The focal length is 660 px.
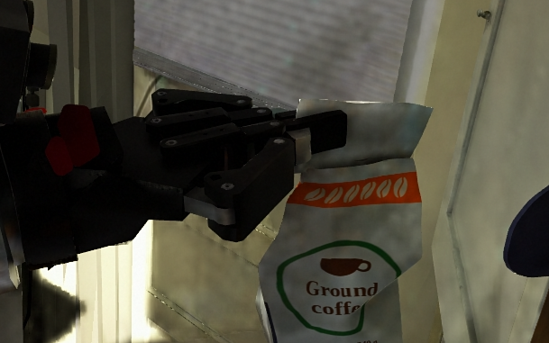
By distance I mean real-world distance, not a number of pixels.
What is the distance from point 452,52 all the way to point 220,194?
69.1 cm

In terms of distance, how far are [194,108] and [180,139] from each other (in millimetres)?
58

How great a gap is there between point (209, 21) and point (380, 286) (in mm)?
994

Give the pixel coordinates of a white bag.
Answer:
(339, 250)

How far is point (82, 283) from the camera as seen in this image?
1.832m

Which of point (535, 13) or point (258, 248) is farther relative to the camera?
point (258, 248)

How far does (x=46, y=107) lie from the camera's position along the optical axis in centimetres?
170.3

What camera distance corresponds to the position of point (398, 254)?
0.413m

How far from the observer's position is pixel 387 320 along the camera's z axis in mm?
446

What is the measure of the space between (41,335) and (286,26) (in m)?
1.399

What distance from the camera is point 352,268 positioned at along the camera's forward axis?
0.408m

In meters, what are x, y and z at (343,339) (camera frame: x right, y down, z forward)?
(0.045, 0.109, 0.428)

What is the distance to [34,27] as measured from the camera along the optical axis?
64.11 inches

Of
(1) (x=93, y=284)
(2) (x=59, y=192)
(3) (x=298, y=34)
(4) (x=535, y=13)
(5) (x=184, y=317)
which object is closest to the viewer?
(2) (x=59, y=192)

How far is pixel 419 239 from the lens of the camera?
417 mm

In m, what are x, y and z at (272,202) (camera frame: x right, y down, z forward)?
(-0.001, 0.015, 0.325)

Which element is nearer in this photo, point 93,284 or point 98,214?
point 98,214

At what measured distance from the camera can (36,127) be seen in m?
0.299
